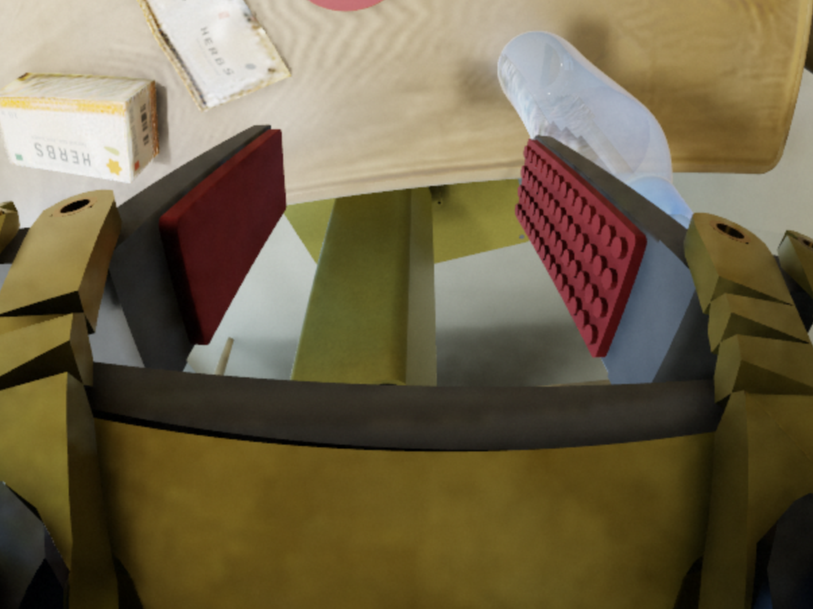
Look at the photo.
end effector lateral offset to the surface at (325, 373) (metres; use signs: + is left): 0.079
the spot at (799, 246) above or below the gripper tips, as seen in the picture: below
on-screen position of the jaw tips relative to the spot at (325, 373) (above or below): above
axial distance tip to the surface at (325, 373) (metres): 0.226
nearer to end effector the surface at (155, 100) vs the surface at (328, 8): surface at (328, 8)
